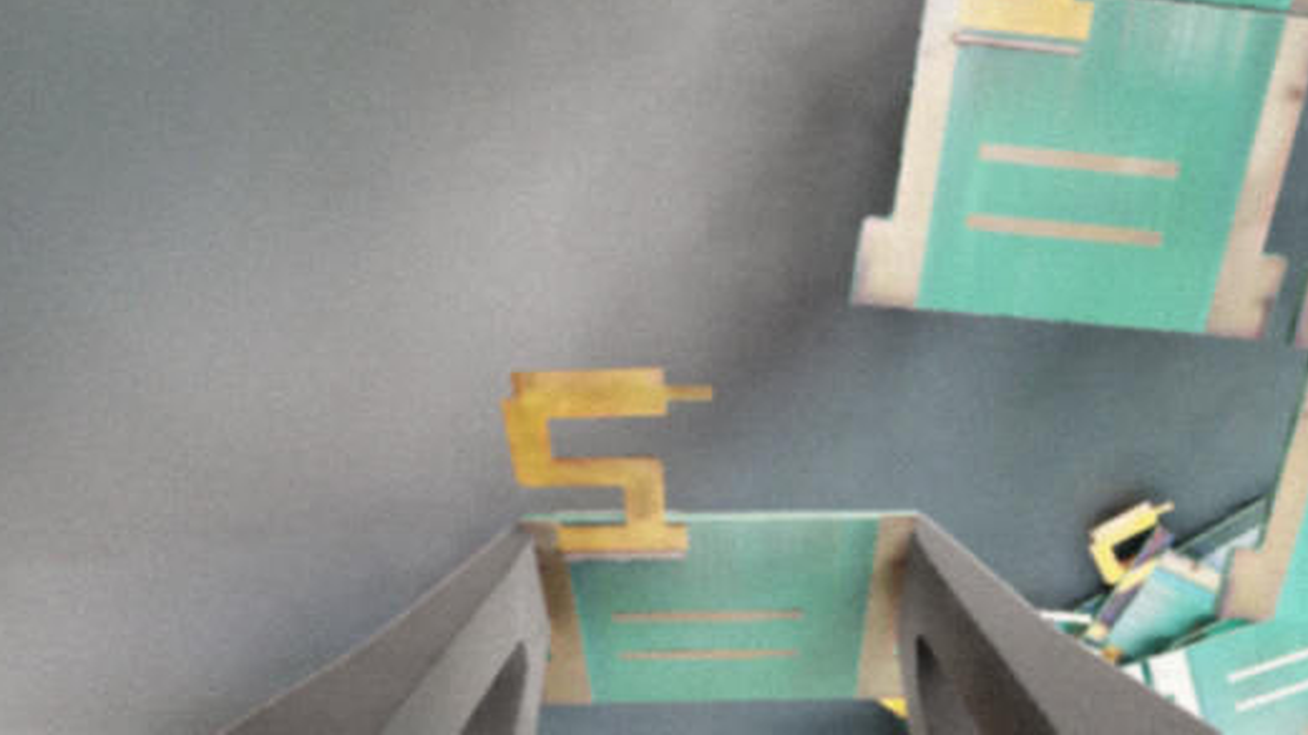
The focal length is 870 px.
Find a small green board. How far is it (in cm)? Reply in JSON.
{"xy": [720, 620], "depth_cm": 11.1}
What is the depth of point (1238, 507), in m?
0.205
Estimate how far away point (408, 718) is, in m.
0.067
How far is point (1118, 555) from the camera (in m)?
0.206
